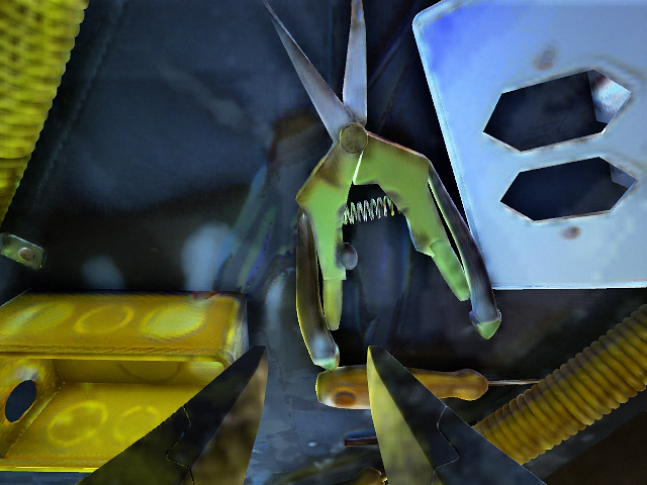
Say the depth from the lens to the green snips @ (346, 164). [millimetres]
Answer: Roughly 134 millimetres from the viewpoint.
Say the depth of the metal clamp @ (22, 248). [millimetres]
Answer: Roughly 164 millimetres from the viewpoint.
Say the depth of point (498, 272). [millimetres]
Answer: Roughly 154 millimetres from the viewpoint.
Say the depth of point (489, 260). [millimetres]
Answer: Roughly 153 millimetres from the viewpoint.
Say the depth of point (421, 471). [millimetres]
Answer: Roughly 69 millimetres from the viewpoint.
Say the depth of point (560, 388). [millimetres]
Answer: Roughly 171 millimetres from the viewpoint.
